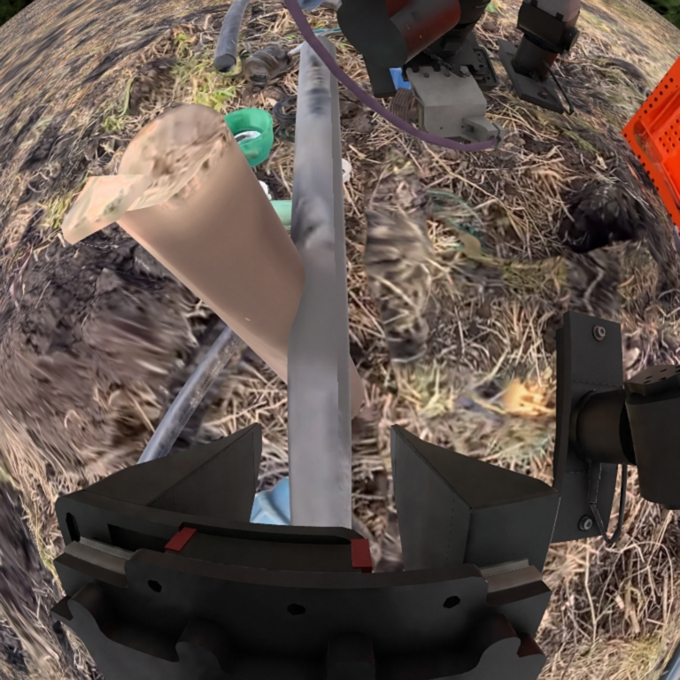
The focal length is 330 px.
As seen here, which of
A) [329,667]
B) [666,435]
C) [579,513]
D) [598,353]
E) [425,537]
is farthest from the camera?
[598,353]

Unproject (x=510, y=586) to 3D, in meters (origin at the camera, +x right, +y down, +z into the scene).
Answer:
(0.025, 0.037, 0.036)

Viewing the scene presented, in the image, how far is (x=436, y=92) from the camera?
0.702 feet

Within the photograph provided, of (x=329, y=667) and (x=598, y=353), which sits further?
(x=598, y=353)

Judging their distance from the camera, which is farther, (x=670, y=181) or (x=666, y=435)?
(x=670, y=181)

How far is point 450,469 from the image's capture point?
7.1 cm

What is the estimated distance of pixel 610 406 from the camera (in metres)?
0.19

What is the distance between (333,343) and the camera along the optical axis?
0.14 metres

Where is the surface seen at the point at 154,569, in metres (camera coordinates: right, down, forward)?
(-0.025, 0.031, 0.032)

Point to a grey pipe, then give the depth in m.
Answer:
(321, 217), 0.144 m

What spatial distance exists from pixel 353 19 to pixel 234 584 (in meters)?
0.25

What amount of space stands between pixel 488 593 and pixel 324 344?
110 millimetres

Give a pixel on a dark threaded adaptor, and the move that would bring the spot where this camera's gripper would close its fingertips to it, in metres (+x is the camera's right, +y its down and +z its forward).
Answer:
(273,63), offset (-0.087, -0.428, 0.213)

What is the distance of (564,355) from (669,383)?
133mm

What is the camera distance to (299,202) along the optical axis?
148 mm

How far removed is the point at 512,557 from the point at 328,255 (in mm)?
128

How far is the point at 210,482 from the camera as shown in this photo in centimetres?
7.6

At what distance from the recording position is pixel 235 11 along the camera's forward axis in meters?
0.38

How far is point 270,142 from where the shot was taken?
0.32 metres

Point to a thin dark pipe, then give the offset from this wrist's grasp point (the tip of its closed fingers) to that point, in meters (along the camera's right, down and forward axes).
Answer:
[195, 387], offset (-0.102, -0.012, 0.102)
